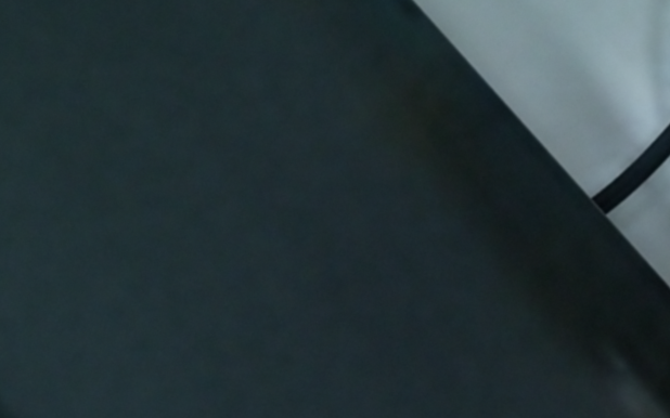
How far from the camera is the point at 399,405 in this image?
60.9 centimetres

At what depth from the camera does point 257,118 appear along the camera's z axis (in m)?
0.643

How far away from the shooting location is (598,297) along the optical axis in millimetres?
620

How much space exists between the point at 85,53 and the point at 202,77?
0.059 ft

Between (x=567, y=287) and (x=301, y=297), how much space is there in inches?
1.46

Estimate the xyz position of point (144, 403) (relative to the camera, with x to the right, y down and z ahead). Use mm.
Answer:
(-26, 27, 612)

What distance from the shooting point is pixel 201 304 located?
622mm

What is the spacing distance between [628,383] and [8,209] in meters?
0.093

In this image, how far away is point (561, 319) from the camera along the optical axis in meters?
0.618

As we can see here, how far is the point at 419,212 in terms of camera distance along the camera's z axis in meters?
0.631

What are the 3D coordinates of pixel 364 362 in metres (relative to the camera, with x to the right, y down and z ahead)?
(0.004, 0.021, 0.614)

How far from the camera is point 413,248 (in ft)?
2.056

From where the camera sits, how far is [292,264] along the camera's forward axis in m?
0.626

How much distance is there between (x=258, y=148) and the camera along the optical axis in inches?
25.18

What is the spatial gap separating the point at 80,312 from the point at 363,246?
0.041 m

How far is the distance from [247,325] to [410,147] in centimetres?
3.9

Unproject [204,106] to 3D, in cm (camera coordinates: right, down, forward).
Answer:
(-1.9, -1.5, 64.5)

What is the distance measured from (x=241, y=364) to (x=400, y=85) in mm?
55
